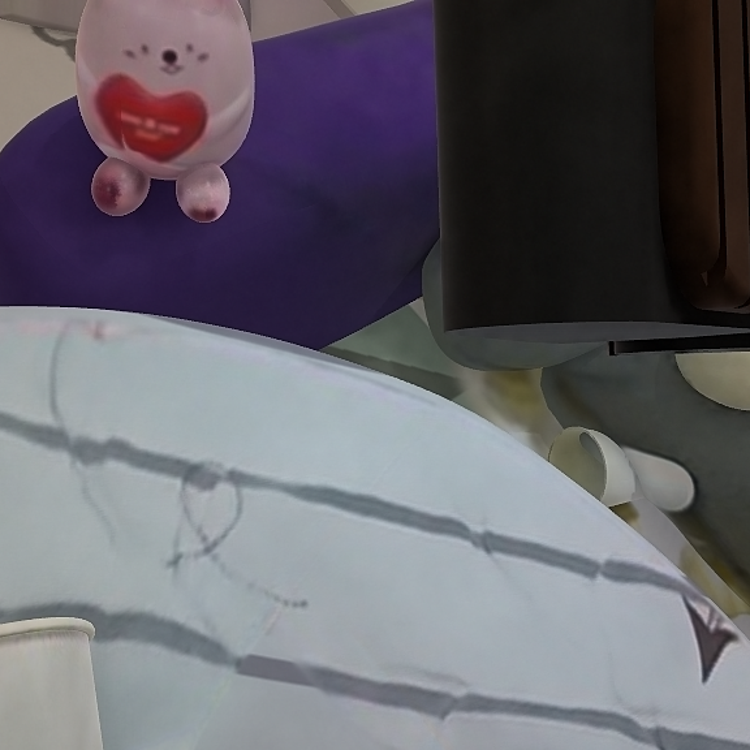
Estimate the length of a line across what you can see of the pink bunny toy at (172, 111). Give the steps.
Physical size ≈ 9.8 cm
Edge pixels: (81, 111), (252, 111)
Apparent size = 252 - 81 = 171 px
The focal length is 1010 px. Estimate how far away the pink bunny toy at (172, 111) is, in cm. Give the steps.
Distance from the camera = focal length · physical size / apparent size = 1010 · 9.8 / 171 = 57.9 cm
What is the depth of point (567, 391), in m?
0.872
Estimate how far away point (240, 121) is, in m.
0.592
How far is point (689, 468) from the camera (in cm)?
80.6
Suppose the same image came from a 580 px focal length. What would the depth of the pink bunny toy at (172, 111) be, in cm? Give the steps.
Distance from the camera = focal length · physical size / apparent size = 580 · 9.8 / 171 = 33.2 cm
